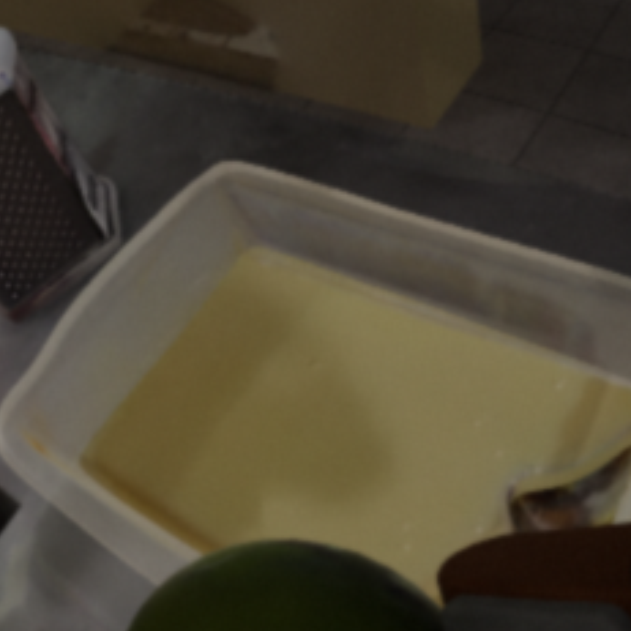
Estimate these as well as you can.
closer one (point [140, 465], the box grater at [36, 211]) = Point [140, 465]
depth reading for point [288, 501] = 285 millimetres
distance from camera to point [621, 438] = 264 millimetres
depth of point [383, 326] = 325 millimetres
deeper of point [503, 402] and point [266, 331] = Point [266, 331]
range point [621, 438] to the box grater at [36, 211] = 342 millimetres
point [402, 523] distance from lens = 269 millimetres
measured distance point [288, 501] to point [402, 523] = 49 millimetres
